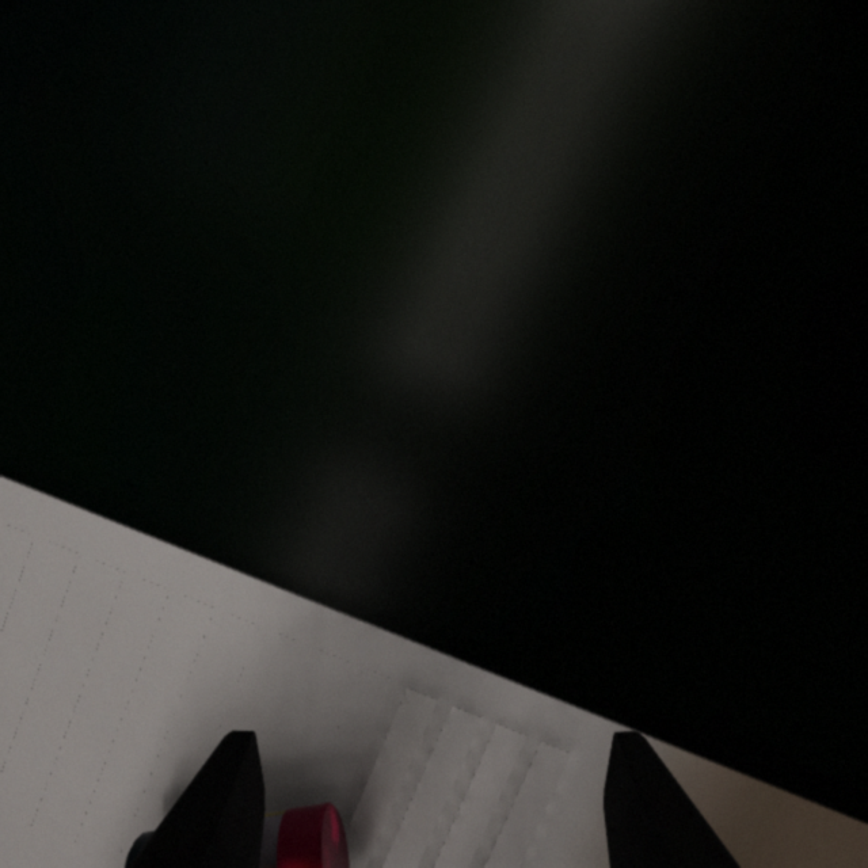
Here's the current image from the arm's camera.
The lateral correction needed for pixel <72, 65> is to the left.
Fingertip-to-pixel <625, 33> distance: 11.6 cm.
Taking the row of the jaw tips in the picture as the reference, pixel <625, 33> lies above it.
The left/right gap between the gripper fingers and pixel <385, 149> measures 0.8 cm left.
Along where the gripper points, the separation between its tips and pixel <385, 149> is 7.9 cm.
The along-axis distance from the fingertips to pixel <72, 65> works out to 8.6 cm.
